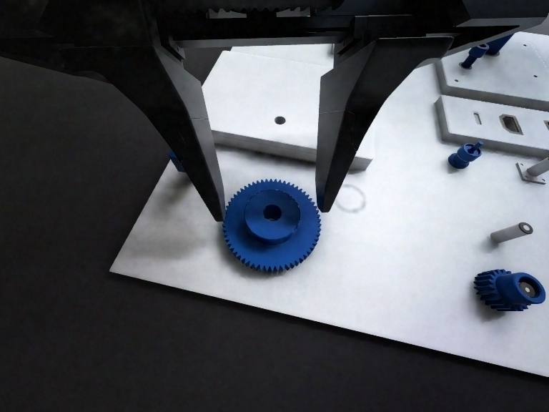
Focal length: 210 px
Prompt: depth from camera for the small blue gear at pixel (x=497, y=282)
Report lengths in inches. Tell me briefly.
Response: It's roughly 4.7 in from the lens.

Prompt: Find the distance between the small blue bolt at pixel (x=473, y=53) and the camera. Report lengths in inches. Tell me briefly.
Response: Somewhere near 8.1 in.

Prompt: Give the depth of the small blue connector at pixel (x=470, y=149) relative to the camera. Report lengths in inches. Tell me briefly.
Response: It's roughly 6.3 in from the lens.

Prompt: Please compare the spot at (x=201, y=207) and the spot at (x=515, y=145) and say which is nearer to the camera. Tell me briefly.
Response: The closer one is the spot at (x=201, y=207).

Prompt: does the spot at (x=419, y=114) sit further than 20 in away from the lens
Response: No.

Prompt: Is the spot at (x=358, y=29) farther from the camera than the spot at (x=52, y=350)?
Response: No.

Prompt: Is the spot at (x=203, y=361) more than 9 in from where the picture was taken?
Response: No.

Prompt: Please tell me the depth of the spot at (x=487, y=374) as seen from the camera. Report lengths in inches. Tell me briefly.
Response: It's about 4.5 in away.

